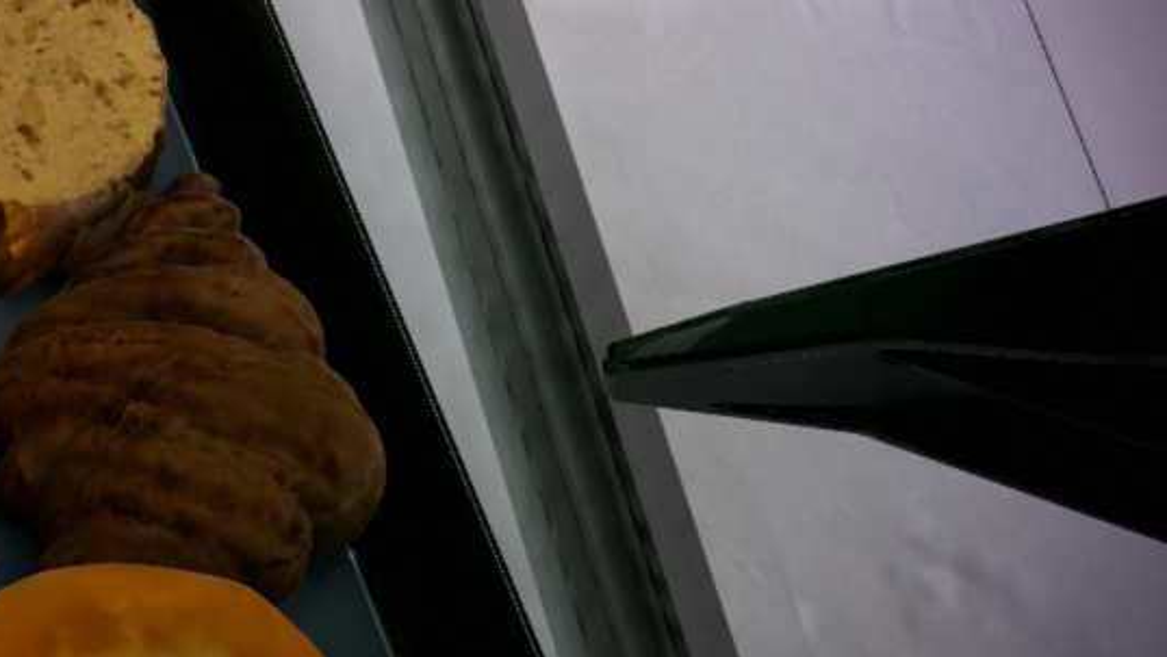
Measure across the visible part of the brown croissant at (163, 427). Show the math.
Physical size ~ 7.5 cm
Edges: (58, 293), (294, 593)
Size in pixels = sqrt((294 - 58)**2 + (593 - 293)**2) = 382 px
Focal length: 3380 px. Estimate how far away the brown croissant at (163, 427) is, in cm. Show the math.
Distance = focal length * physical size / size in pixels = 3380 * 7.5 / 382 = 66.4 cm
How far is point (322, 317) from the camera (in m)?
0.714
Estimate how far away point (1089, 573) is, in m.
0.769
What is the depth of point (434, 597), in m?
0.688
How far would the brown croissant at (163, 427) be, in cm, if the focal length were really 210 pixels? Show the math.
Distance = focal length * physical size / size in pixels = 210 * 7.5 / 382 = 4.1 cm
